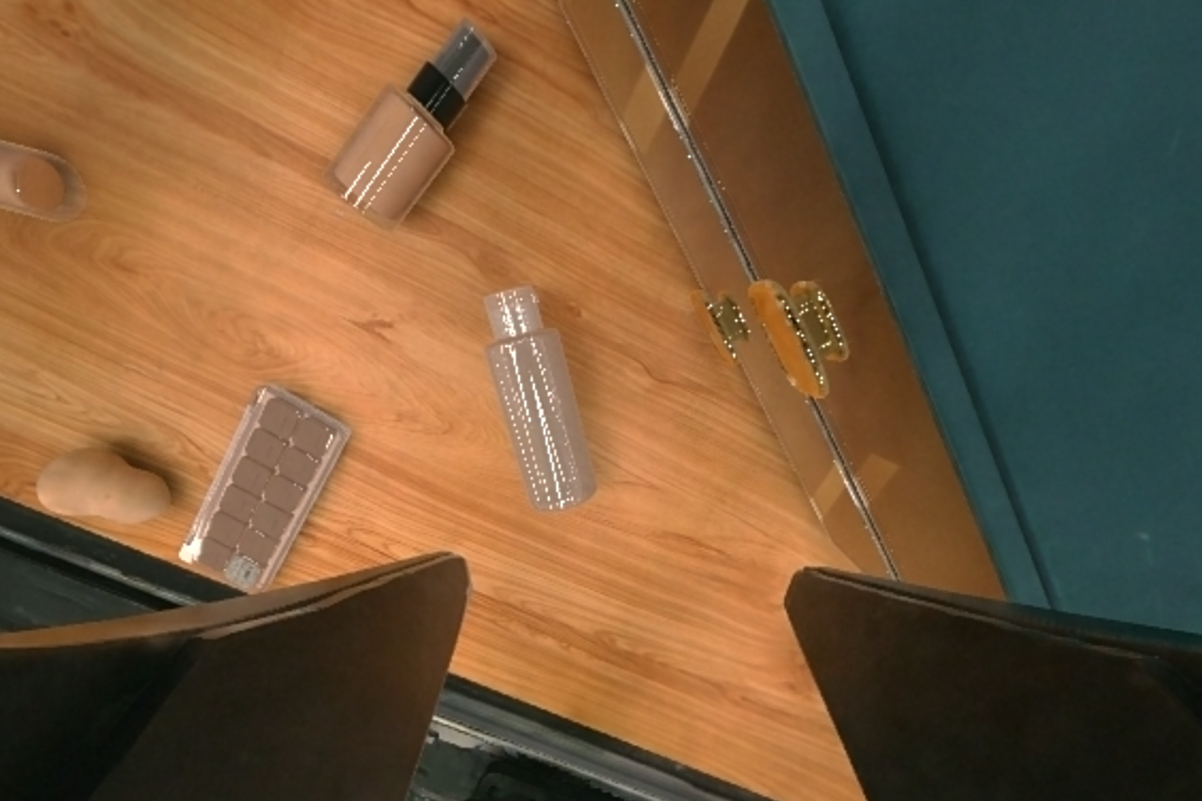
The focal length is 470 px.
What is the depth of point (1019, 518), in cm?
11.9
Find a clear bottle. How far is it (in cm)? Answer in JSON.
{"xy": [529, 363], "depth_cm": 22.9}
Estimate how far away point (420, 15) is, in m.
0.223
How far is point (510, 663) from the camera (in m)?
0.325
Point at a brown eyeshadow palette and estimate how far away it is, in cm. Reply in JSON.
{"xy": [261, 493], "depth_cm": 27.7}
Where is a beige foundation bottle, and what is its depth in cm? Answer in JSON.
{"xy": [382, 160], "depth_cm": 20.8}
